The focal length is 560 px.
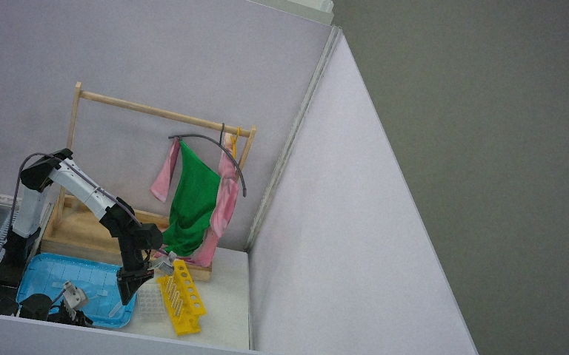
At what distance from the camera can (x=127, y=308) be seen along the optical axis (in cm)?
177.0

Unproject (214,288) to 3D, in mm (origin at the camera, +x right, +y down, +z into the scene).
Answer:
(-246, 389, 1977)

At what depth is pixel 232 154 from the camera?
1762mm

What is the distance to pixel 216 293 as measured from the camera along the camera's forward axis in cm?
195.8

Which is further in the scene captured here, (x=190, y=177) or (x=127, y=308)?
(x=190, y=177)

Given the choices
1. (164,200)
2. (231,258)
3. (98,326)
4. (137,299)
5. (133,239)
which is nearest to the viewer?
(133,239)

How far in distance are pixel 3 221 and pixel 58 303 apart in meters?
0.401

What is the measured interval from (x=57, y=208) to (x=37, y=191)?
405 mm

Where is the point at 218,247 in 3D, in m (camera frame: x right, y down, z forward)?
(-0.253, 0.267, 2.149)

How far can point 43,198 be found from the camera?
1602mm

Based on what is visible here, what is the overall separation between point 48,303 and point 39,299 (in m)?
0.024

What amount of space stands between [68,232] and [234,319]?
25.30 inches

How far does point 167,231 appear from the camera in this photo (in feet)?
6.442

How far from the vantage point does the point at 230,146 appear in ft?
5.887

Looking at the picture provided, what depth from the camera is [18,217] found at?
1632mm

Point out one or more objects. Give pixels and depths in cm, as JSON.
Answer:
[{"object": "green cloth garment", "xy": [184, 228], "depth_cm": 191.7}, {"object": "grey hanger", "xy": [197, 135], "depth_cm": 188.7}]

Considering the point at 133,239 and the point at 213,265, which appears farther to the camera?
the point at 213,265

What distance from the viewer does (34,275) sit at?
174.9cm
